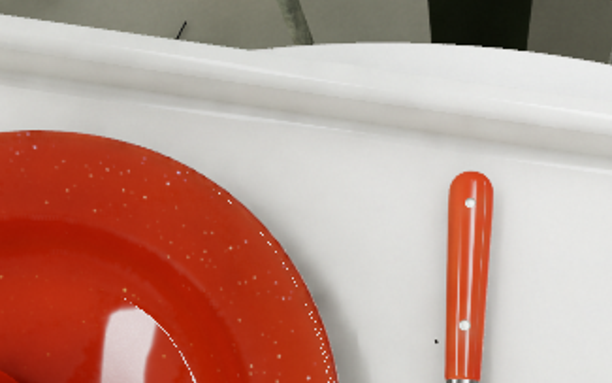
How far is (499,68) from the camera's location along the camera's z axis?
31.7 cm

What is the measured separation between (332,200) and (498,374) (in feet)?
0.328

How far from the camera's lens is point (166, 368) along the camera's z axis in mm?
282

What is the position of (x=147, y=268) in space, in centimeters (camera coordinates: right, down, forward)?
(-6.0, 3.2, 29.6)

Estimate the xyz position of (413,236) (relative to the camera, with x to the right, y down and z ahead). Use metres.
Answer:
(0.044, 0.018, 0.286)

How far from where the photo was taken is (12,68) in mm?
353

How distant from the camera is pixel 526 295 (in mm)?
265

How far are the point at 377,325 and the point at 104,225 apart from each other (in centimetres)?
11.4

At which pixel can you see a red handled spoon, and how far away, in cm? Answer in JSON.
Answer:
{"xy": [462, 272], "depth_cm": 26.2}

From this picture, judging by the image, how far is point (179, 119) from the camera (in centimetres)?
33.3

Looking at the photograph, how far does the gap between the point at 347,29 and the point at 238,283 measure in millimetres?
1029

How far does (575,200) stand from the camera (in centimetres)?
27.7

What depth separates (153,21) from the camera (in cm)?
133.4

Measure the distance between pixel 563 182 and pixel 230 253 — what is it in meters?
0.137

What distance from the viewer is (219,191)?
11.21 inches
